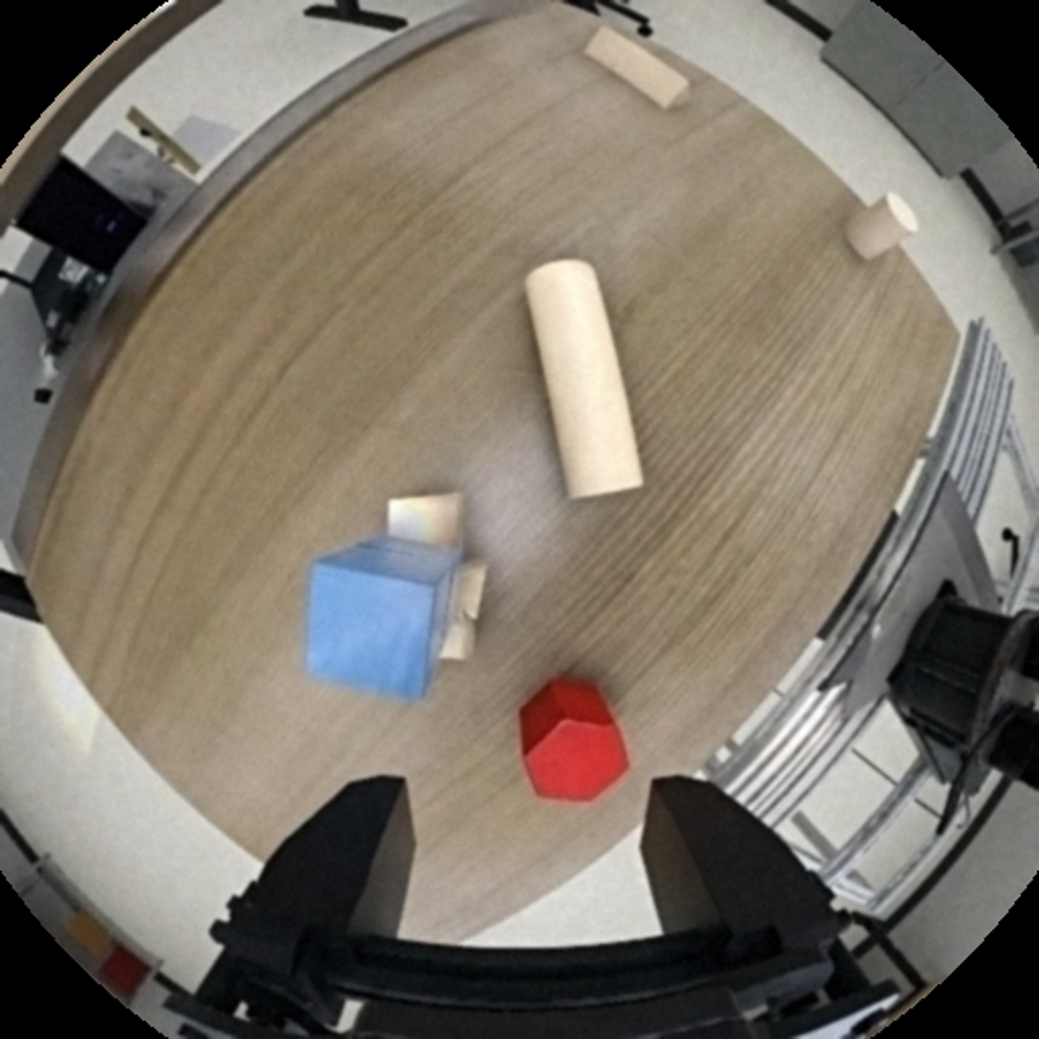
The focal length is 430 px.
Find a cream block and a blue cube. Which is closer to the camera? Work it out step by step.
Cream block: at (447, 516), depth ≈ 15.2 cm
Blue cube: at (382, 624), depth ≈ 9.2 cm
Compare the depths: 9.2 < 15.2
Answer: blue cube
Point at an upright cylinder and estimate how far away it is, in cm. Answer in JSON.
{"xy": [883, 218], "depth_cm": 14.7}
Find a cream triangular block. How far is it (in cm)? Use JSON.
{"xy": [640, 72], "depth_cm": 16.3}
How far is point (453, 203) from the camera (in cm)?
17.6
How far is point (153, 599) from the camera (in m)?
0.18
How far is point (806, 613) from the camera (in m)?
0.19
